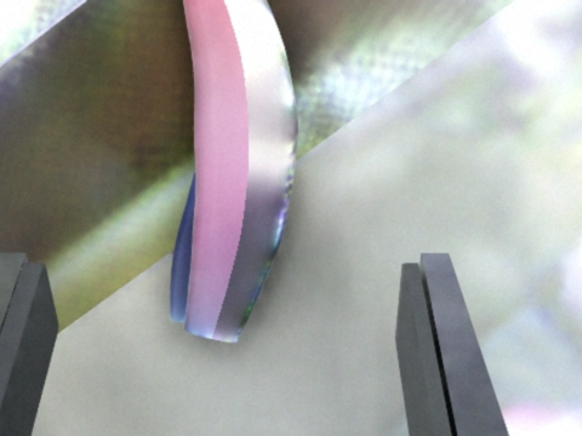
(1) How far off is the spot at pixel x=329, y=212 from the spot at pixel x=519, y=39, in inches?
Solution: 2.2 in or so.
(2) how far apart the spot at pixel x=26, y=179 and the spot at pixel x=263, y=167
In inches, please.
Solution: ~2.2 in
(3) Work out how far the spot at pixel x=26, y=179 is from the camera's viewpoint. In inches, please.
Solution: Estimated at 7.5 in.
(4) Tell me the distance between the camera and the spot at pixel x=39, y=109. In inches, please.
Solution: The camera is 7.4 in from the spot at pixel x=39, y=109.
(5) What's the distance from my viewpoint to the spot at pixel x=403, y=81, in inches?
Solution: The depth is 7.4 in.
